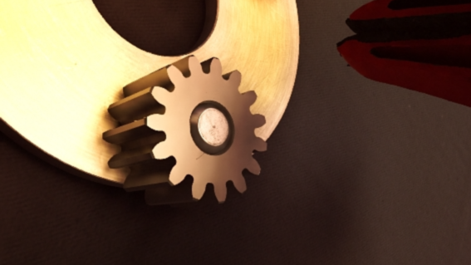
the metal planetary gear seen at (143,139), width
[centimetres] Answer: about 4.2 centimetres
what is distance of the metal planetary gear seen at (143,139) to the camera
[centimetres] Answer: about 13.5 centimetres
